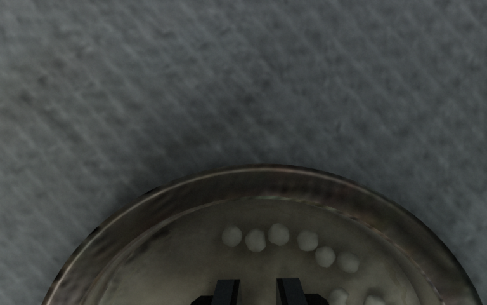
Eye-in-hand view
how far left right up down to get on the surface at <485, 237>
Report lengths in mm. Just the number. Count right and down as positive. (80, -15)
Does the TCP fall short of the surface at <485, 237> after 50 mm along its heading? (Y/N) N
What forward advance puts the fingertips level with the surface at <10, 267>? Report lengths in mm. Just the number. 33
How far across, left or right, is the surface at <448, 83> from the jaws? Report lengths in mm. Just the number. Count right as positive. 65
